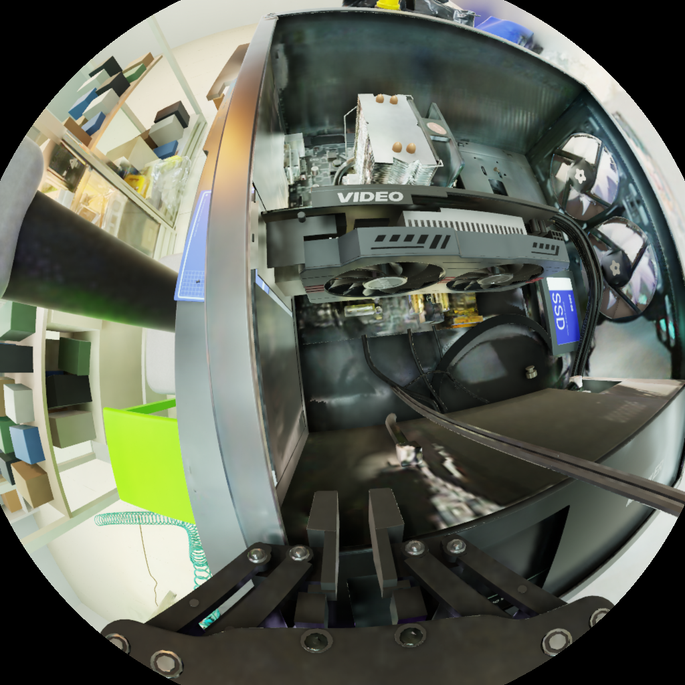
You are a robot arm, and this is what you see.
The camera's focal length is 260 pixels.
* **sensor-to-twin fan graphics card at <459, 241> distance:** 119 mm
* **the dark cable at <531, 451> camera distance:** 58 mm
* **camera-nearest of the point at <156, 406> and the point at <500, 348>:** the point at <500, 348>
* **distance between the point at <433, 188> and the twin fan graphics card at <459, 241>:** 30 mm
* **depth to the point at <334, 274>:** 135 mm
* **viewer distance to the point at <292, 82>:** 158 mm
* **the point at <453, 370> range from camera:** 227 mm
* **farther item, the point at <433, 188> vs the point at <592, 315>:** the point at <592, 315>
